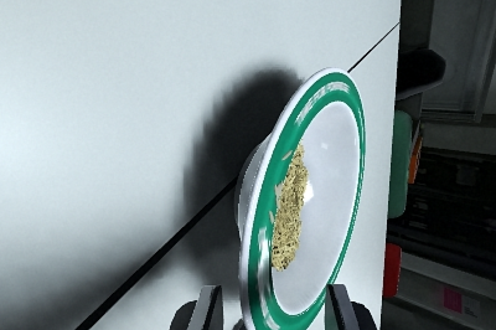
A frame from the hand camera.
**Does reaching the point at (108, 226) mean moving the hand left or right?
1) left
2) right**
1)

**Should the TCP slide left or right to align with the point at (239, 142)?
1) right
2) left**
2)

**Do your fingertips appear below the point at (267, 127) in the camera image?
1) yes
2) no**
1)

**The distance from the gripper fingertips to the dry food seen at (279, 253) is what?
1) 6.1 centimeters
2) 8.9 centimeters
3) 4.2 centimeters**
1)

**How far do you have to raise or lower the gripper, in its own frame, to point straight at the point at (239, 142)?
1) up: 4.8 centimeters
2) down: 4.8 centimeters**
1)

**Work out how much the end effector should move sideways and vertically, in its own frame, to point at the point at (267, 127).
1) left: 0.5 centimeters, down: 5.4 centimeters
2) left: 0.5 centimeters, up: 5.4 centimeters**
2)

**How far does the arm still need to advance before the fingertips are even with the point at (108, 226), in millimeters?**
7 millimeters

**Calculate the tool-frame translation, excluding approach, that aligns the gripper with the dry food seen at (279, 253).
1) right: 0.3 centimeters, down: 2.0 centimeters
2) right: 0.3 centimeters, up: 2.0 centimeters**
1)

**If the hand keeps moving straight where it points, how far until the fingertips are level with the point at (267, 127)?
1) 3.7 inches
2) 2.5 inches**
1)

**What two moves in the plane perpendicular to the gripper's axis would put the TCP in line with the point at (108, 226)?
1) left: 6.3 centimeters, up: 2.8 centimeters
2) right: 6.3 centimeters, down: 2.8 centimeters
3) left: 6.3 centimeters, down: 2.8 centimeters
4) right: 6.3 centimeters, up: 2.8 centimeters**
1)

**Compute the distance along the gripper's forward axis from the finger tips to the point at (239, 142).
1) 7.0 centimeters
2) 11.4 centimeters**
1)

